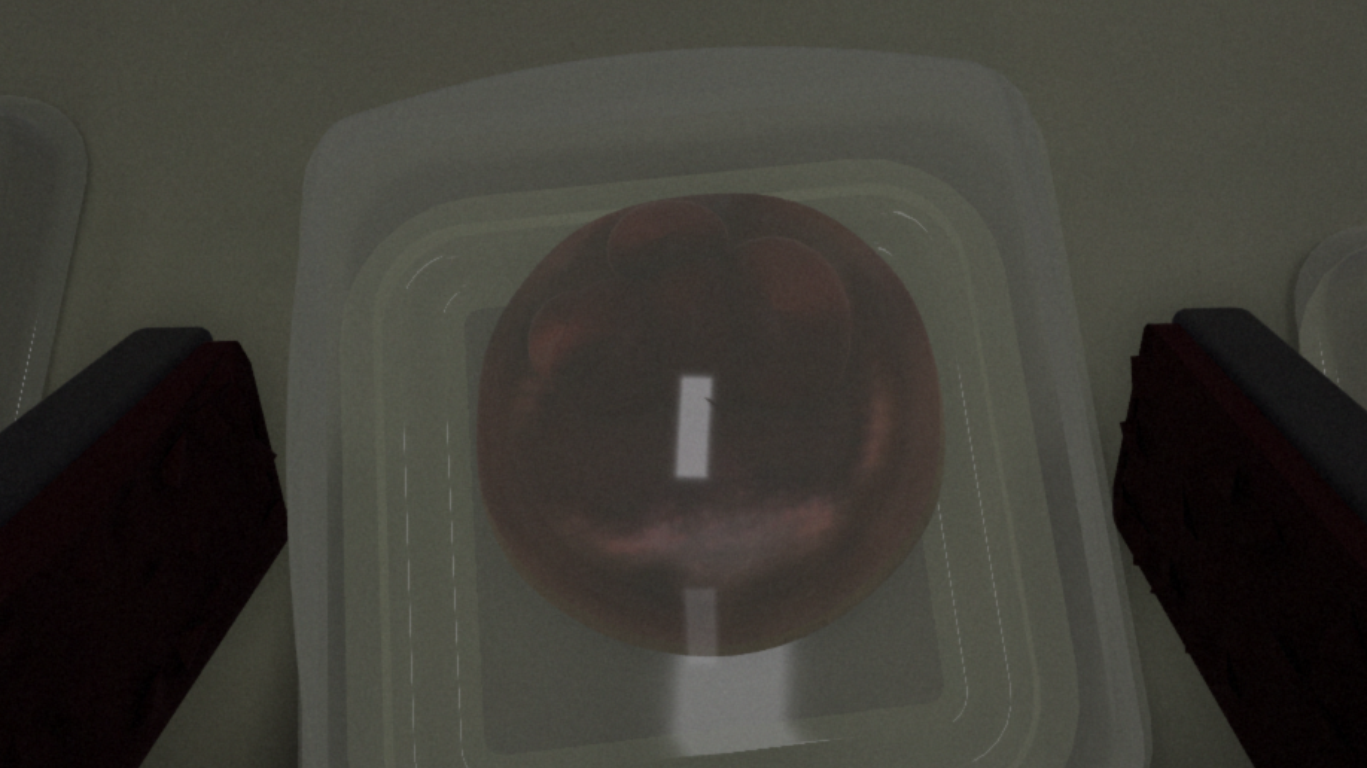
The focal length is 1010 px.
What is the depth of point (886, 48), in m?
0.12
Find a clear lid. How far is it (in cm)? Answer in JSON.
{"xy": [636, 625], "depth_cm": 5.7}
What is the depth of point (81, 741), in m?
0.05
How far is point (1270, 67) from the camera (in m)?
0.12
